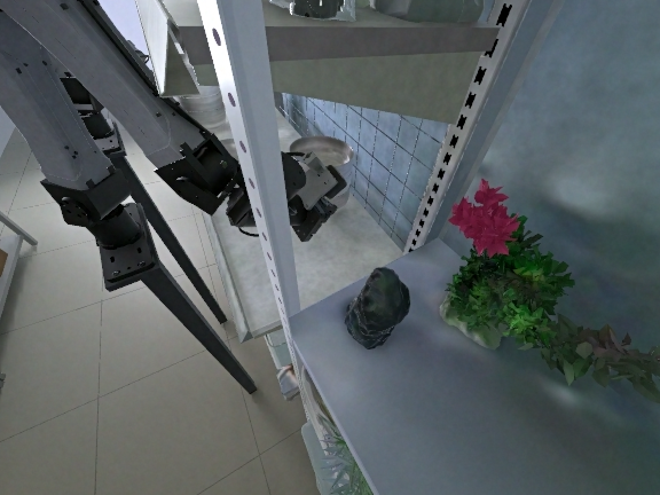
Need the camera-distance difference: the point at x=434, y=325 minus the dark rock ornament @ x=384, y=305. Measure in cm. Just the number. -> 8.8
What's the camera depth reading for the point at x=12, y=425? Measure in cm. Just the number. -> 133.6
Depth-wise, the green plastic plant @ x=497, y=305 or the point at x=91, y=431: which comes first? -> green plastic plant @ x=497, y=305
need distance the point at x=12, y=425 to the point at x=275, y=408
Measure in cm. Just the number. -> 115.3
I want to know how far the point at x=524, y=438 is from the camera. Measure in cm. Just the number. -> 24.9
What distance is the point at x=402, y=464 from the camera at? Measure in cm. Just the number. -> 24.1
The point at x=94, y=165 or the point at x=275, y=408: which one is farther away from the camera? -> point at x=275, y=408
